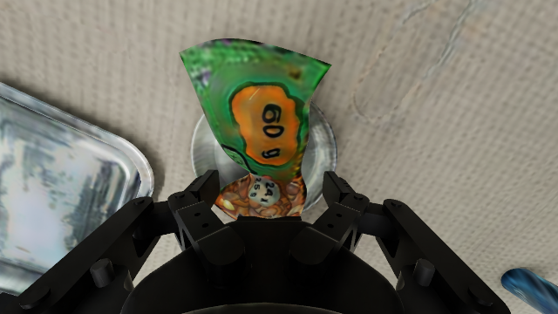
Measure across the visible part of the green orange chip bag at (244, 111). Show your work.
True size ≈ 15.0 cm
Endpoints: (225, 214), (258, 41)
Apparent size = √((258 − 225)² + (214 − 41)²) = 176 px
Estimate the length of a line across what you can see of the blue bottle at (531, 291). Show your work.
True size ≈ 3.9 cm
Endpoints: (524, 302), (541, 277)
Apparent size = √((541 − 524)² + (302 − 277)²) = 30 px
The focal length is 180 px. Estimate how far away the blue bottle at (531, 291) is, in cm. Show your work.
Depth = focal length × true size / apparent size = 180 × 3.9 / 30 = 23.4 cm
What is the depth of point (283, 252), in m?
0.067
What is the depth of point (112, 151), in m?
0.187
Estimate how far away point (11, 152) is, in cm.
18.4
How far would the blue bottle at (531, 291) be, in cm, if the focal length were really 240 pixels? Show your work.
Depth = focal length × true size / apparent size = 240 × 3.9 / 30 = 31.2 cm
